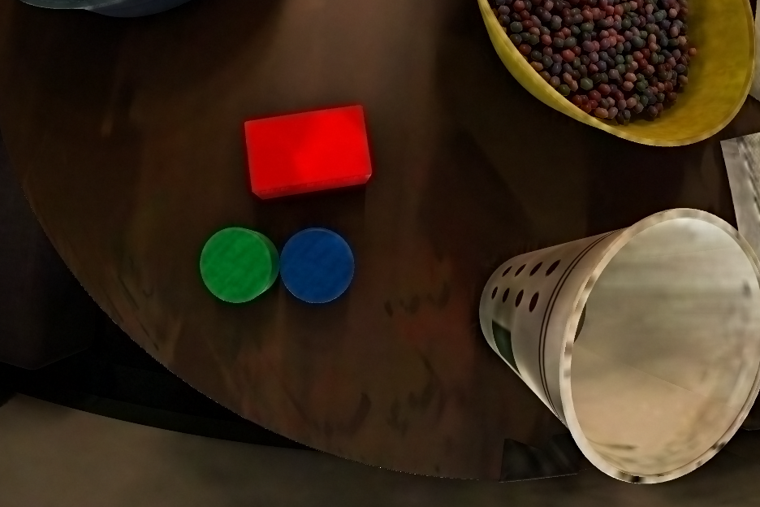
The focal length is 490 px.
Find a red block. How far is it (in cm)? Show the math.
Position in the image: (315, 154)
Opposite edges: (248, 161), (367, 143)
Size in the image = sqrt((367 - 248)^2 + (161 - 143)^2) = 120 px
Actual size ≈ 5.2 cm
Depth = focal length * actual size / size in the image = 490 * 5.2 / 120 = 21.2 cm
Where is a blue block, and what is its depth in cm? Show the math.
Position in the image: (305, 257)
Opposite edges: (316, 227), (316, 303)
Size in the image = 303 - 227 = 76 px
Actual size ≈ 3.1 cm
Depth = focal length * actual size / size in the image = 490 * 3.1 / 76 = 20.0 cm
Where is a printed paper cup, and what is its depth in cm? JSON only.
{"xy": [635, 366], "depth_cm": 20.5}
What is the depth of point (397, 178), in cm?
24.1
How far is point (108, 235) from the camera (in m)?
0.203
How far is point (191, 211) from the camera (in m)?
0.215
